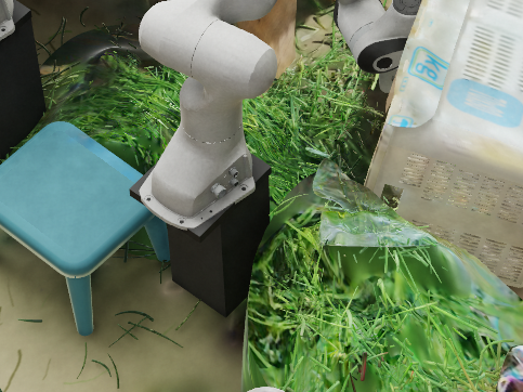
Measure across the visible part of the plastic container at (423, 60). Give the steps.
Actual span ~ 9.0 cm
Edge pixels: (401, 54), (448, 68)
Span in the image = sqrt((448 - 401)**2 + (68 - 54)**2) = 49 px
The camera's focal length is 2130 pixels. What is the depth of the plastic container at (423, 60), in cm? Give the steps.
Depth = focal length * actual span / span in the image = 2130 * 9.0 / 49 = 391.2 cm
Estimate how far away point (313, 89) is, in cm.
447.1
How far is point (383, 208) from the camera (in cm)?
393.8
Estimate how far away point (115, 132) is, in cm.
423.3
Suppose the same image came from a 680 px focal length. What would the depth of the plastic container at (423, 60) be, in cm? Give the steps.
Depth = focal length * actual span / span in the image = 680 * 9.0 / 49 = 124.9 cm
